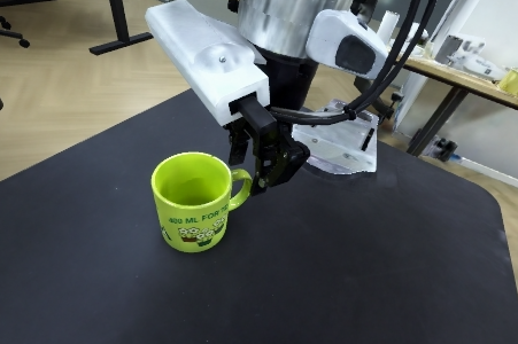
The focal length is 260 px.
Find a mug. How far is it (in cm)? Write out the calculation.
Pixel: (194, 184)
Endpoints: (170, 245), (214, 157)
Apparent size = sqrt((214 - 170)^2 + (245 - 157)^2) = 98 px
Physical size: about 12.1 cm
Depth = focal length * physical size / apparent size = 260 * 12.1 / 98 = 32.1 cm
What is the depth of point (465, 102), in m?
1.733
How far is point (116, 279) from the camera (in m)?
0.290
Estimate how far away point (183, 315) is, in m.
0.278
